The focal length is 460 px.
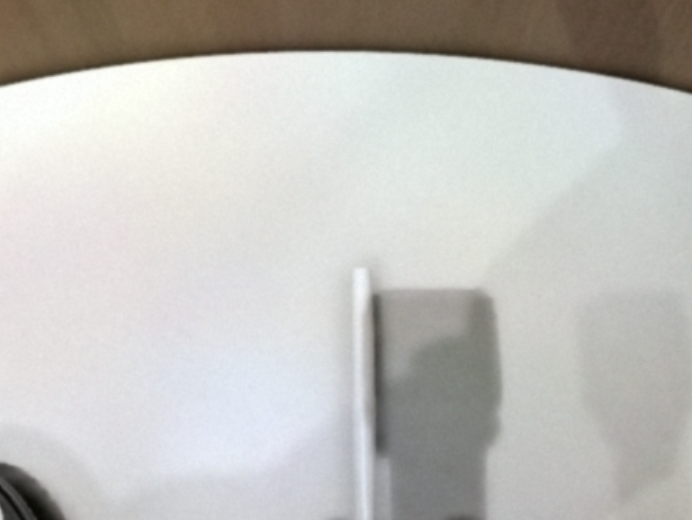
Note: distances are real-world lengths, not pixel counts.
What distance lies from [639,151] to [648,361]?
0.108 meters

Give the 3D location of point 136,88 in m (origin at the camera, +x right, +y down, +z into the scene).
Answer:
(-0.111, -0.091, 0.215)

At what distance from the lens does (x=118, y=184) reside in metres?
0.190

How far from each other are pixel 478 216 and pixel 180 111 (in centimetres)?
14.7

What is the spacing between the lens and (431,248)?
0.175m

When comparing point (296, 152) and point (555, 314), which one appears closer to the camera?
point (555, 314)

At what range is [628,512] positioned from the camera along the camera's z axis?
0.130m

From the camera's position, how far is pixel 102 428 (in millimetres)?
146

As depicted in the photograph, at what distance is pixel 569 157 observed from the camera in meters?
0.193

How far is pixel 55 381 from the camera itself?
0.153m

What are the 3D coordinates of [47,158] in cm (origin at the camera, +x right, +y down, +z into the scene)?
(-15.3, -5.2, 19.8)

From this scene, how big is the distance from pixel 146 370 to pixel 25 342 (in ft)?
0.203

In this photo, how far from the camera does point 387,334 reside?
0.161 m

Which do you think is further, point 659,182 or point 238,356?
point 659,182

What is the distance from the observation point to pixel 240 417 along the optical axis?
0.490 feet

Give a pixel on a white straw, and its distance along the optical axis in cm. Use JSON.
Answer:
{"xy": [360, 274], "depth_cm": 16.1}

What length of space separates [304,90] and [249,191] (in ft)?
0.202
